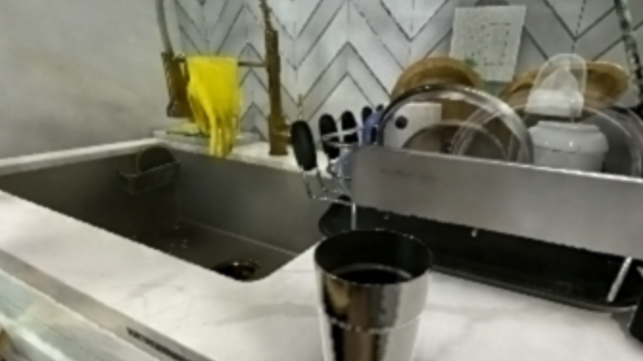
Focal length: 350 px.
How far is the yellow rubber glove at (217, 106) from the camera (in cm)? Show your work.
Actual size ≈ 9.9 cm
Opposite edges: (192, 109), (241, 105)
Size in pixels = √((241 - 192)² + (109 - 105)²) = 49 px
Depth = focal length · actual size / size in pixels = 350 · 9.9 / 49 = 70.7 cm
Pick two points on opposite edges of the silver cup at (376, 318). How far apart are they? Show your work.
Actual size ≈ 5.7 cm
Opposite edges: (321, 318), (421, 318)
Size in pixels = 421 - 321 = 100 px
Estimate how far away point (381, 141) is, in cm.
36.5
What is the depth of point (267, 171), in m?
0.825
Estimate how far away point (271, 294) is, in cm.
32.5
